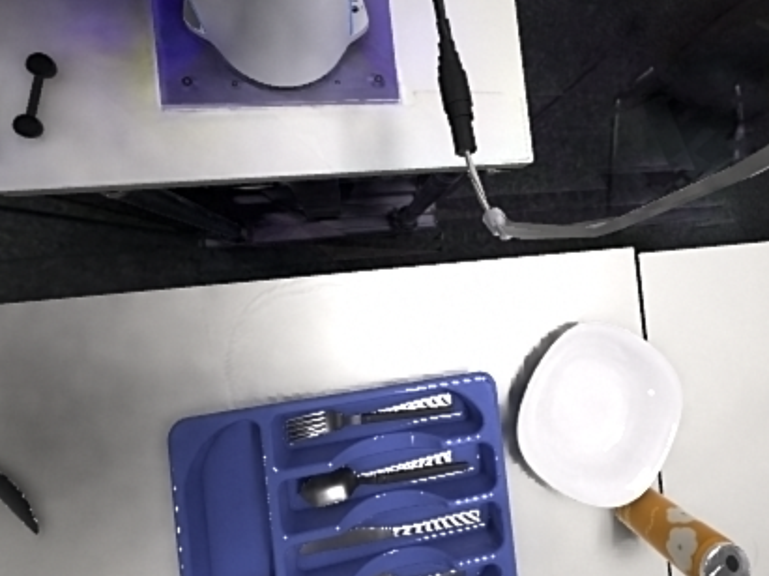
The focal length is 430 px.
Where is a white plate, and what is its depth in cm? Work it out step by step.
Location: (622, 399)
Endpoints: (561, 492), (639, 336)
Apparent span = √((639 − 561)² + (492 − 336)²) = 174 px
Actual span ≈ 21.3 cm
Depth = focal length × actual span / apparent span = 430 × 21.3 / 174 = 52.6 cm
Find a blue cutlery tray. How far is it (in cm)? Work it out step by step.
Location: (242, 507)
Endpoints: (177, 560), (510, 508)
Apparent span = √((510 − 177)² + (560 − 508)²) = 337 px
Actual span ≈ 34.7 cm
Depth = focal length × actual span / apparent span = 430 × 34.7 / 337 = 44.3 cm
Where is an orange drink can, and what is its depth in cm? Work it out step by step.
Location: (661, 532)
Endpoints: (669, 560), (703, 521)
Apparent span = √((703 − 669)² + (560 − 521)²) = 52 px
Actual span ≈ 5.4 cm
Depth = focal length × actual span / apparent span = 430 × 5.4 / 52 = 44.7 cm
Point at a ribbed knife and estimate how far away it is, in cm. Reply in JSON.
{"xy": [365, 537], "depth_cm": 49.2}
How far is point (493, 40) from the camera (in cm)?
53.2
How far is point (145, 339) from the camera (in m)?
0.463
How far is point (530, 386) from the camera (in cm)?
50.2
